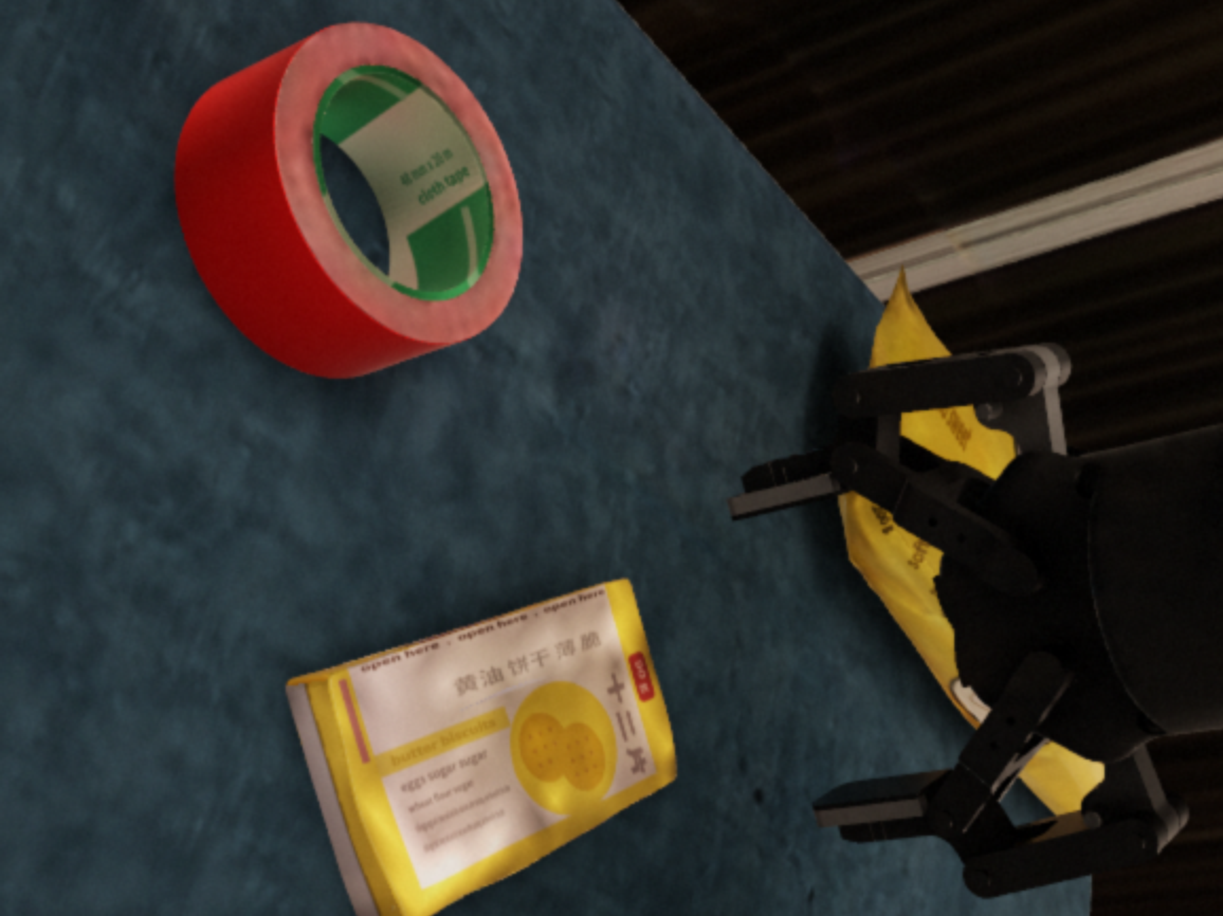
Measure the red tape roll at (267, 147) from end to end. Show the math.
Physical span ≈ 9.7 cm
Endpoints: (273, 55), (423, 354)
Span in pixels = √((423 − 273)² + (354 − 55)²) = 335 px
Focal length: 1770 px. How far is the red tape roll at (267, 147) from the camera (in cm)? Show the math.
Distance = focal length × physical span ÷ span in pixels = 1770 × 9.7 ÷ 335 = 51.3 cm
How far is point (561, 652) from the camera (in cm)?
60.9
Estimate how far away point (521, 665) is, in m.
0.590
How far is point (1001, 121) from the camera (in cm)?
100.2
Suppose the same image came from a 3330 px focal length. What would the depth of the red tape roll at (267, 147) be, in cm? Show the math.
Distance = focal length × physical span ÷ span in pixels = 3330 × 9.7 ÷ 335 = 96.4 cm
